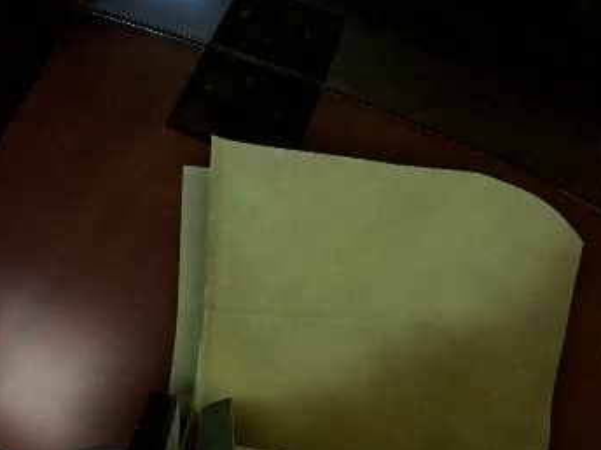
Operator: In this picture, how far from the camera is the spot at x=23, y=47?
Robot: 30.9 inches
Operator: Could you estimate how far the spot at x=369, y=370 is from the camera?
Robot: 4.9 inches
Operator: Give me the range from the camera to the spot at x=205, y=388.
Robot: 4.0 inches
Operator: Where along the depth axis is the spot at x=509, y=417, counting from the camera?
Robot: 5.1 inches
Operator: Check whether the distance from the camera to the spot at x=144, y=65 is below 3 inches.
Robot: No
Operator: What's the z-distance of the spot at x=531, y=241 from the camera?
Robot: 5.8 inches
Operator: Need depth of the spot at x=414, y=274 from the camera.
Robot: 5.3 inches
Operator: What distance separates the spot at x=144, y=65 from the spot at x=509, y=417?
Robot: 6.7 inches
